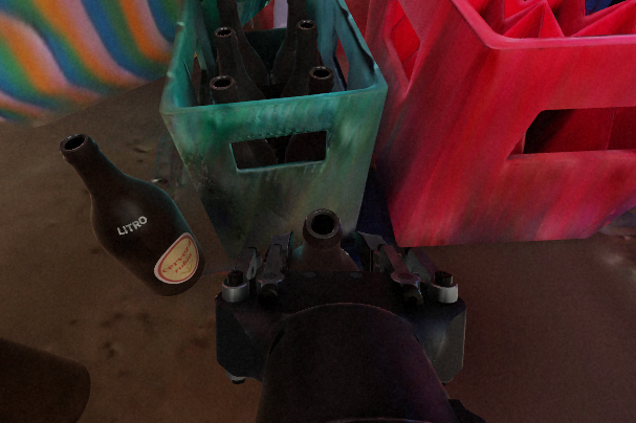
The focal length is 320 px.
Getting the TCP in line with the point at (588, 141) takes 33.2 cm right and 6.5 cm up.
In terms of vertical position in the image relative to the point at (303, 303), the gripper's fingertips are further up.
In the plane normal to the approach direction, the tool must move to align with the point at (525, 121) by 19.7 cm right and 8.5 cm up.
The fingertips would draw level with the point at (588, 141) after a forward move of 17.2 cm.
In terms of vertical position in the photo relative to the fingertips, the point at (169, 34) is further up.
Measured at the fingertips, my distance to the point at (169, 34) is 44.7 cm.
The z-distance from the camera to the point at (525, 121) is 30.6 cm.
